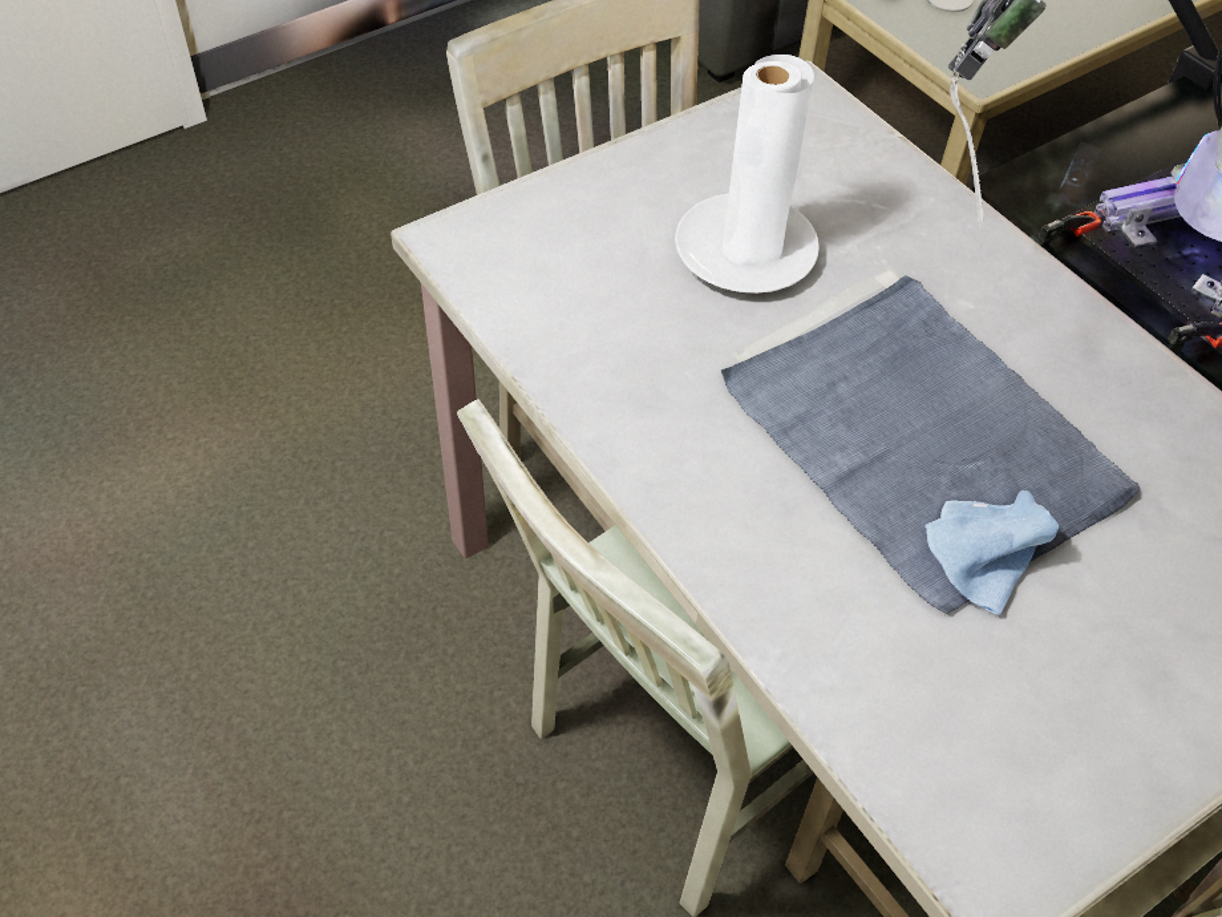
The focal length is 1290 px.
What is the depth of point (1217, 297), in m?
1.745
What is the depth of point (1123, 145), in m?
1.978
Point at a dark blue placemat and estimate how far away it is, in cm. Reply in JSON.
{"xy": [921, 379], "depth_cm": 164.8}
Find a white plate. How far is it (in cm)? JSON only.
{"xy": [802, 253], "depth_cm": 177.0}
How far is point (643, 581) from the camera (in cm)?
182.7
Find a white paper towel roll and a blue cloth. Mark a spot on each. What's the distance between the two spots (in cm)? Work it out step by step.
White paper towel roll: pixel (779, 83), depth ≈ 158.4 cm
Blue cloth: pixel (988, 542), depth ≈ 143.6 cm
Offset in the image plane ≈ 59.7 cm
Depth offset = 158.4 - 143.6 = 14.8 cm
Straight-line distance = √(offset in the image plane² + depth offset²) = √(59.7² + 14.8²) = 61.5 cm
